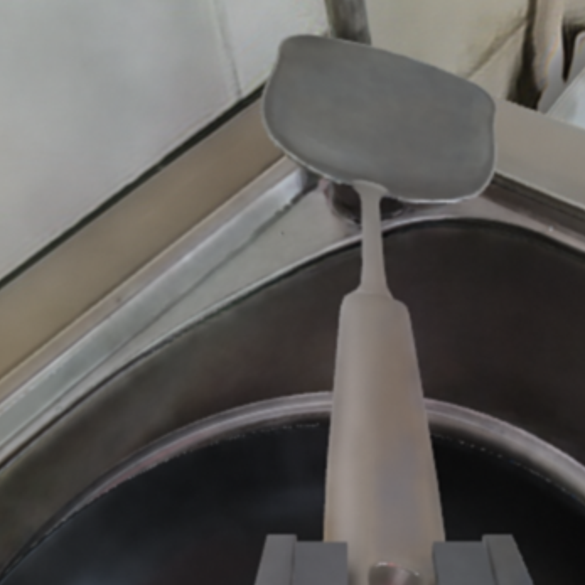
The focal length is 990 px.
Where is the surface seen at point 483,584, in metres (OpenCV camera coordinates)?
(0.026, 0.040, 0.135)

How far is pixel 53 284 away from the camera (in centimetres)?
52.6

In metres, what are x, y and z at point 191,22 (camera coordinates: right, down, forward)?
(-0.057, -0.153, 0.559)

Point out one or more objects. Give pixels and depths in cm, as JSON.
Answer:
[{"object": "metal spatula", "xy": [380, 412], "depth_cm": 19.1}]

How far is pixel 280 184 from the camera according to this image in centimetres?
55.4

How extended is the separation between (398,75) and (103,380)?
20.2cm

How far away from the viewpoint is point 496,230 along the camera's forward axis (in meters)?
0.515

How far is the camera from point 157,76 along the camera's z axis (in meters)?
0.557

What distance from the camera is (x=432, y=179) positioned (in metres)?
0.395

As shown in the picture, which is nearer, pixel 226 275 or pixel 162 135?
pixel 226 275

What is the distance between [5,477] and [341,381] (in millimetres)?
298

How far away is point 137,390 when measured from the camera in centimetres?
49.8

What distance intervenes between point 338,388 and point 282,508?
0.326 metres

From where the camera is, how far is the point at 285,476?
515 millimetres

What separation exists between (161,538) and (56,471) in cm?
6.5

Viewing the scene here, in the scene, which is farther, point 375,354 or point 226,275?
point 226,275

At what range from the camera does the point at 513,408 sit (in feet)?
1.973

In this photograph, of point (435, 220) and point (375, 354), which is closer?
point (375, 354)
